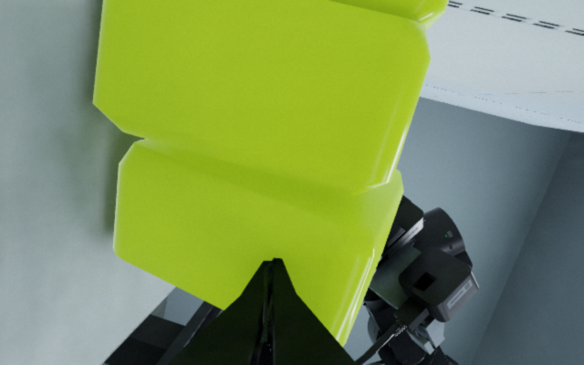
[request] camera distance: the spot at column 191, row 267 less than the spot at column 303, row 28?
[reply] no
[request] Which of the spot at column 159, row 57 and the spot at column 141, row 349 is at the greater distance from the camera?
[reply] the spot at column 141, row 349
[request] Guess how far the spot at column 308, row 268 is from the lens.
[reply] 14.3 cm
